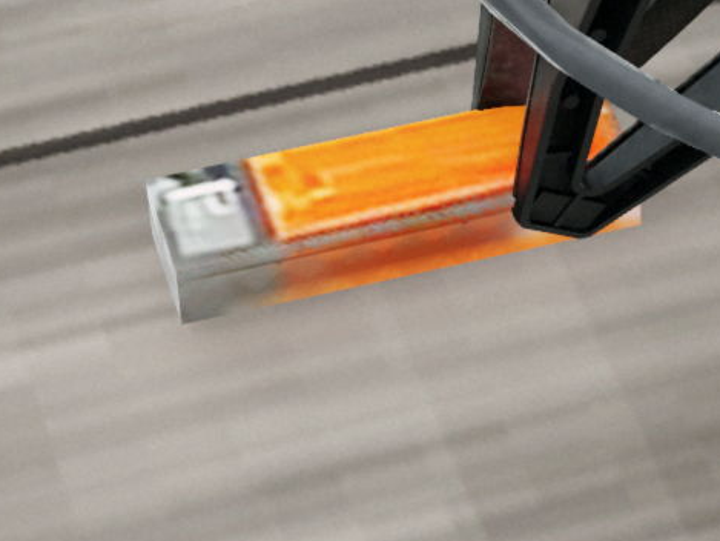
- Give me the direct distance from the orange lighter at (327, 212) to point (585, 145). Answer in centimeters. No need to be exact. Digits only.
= 4
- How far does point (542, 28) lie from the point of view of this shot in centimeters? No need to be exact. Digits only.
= 56
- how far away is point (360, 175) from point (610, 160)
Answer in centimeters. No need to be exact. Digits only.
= 4
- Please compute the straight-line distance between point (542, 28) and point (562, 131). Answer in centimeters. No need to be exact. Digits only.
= 12
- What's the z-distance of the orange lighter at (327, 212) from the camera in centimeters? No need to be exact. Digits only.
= 70
